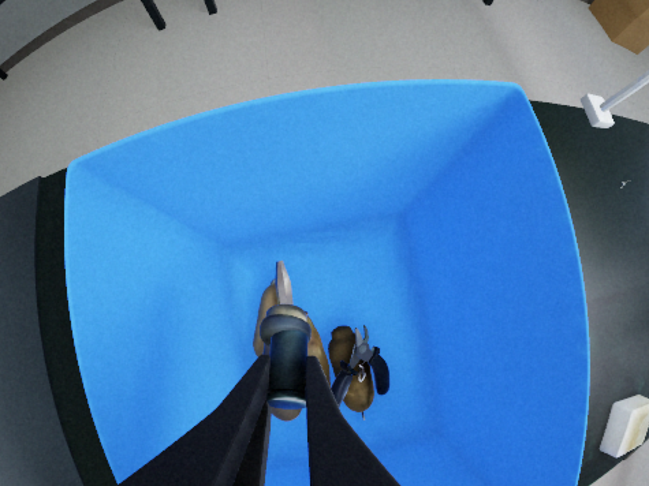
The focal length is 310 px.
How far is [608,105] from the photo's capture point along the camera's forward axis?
27.9cm

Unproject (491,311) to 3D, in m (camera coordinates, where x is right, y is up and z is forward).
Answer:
(0.098, -0.039, 0.158)

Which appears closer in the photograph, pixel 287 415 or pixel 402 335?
pixel 287 415

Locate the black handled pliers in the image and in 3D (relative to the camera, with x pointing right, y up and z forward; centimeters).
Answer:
(381, 377), at (4.8, -11.1, 23.3)

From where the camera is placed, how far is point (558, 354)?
0.102 meters

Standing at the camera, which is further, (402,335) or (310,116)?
(402,335)

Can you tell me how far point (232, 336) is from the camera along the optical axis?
255 mm

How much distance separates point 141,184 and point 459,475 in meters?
0.291

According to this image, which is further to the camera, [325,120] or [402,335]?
[402,335]

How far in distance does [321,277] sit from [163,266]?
143 millimetres

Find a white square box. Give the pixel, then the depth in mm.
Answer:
[616, 418], 235 mm

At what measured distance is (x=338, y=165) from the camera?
0.159 metres

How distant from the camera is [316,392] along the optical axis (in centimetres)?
6.9

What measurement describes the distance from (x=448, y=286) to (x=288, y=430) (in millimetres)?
194

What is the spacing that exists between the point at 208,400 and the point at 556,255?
0.213 metres

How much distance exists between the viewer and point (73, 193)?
0.304 ft

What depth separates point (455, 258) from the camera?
0.194m

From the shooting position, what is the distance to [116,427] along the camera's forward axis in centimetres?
8.5

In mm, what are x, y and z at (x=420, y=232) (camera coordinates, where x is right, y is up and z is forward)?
(81, 9, 249)
